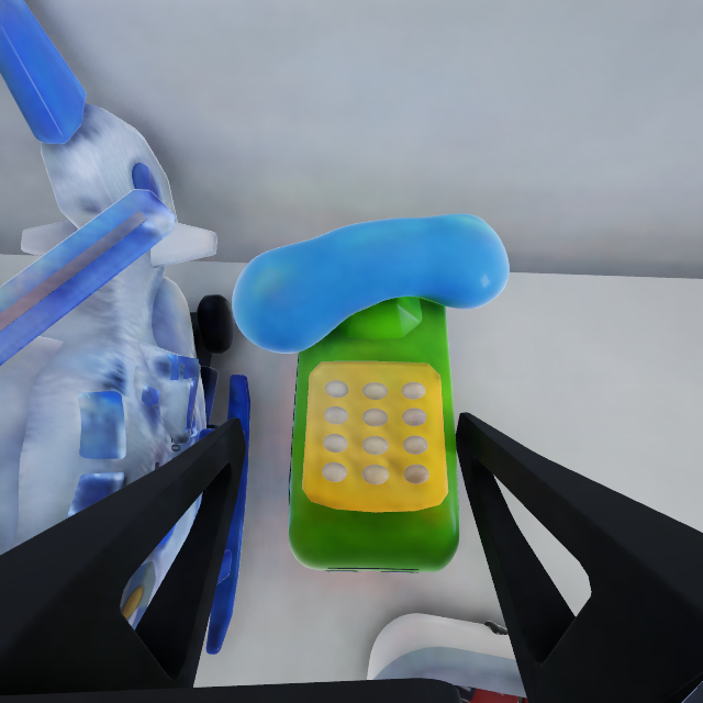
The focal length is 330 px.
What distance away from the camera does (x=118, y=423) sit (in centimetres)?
8.8

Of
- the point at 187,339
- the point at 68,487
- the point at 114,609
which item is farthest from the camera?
the point at 187,339

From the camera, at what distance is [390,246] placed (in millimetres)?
82

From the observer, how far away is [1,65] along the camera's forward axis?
8.5 centimetres

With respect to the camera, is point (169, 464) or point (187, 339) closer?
point (169, 464)

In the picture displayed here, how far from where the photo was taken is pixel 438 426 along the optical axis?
9.4cm

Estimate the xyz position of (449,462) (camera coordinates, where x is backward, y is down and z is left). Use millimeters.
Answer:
(-95, 32, -28)

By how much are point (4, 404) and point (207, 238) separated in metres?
0.078

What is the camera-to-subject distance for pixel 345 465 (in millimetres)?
92

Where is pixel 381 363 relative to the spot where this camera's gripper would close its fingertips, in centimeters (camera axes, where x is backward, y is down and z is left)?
(1.7, -2.4, -0.9)

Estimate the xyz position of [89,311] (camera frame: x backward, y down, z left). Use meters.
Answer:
(-0.107, -0.013, 0.086)

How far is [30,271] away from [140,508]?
0.174ft

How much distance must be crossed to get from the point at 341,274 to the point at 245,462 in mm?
92

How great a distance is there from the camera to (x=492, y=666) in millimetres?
94

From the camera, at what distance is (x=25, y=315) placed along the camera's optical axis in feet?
0.220

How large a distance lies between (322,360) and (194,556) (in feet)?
0.208

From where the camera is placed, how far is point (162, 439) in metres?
0.102

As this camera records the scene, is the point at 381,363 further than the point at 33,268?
Yes

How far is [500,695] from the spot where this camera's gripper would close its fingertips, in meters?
0.117

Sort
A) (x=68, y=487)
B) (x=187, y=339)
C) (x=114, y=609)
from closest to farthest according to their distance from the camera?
(x=114, y=609) < (x=68, y=487) < (x=187, y=339)

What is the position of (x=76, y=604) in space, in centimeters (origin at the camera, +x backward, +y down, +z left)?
(-4.7, 3.6, 3.9)

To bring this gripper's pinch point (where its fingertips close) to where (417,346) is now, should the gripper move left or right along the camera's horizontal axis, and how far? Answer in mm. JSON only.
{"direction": "right", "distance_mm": 21}

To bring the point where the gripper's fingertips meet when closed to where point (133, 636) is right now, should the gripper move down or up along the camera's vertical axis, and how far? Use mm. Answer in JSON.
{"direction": "down", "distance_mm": 24}

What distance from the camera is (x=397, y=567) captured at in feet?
0.320

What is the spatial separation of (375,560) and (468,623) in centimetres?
8.0

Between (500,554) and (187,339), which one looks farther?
(187,339)
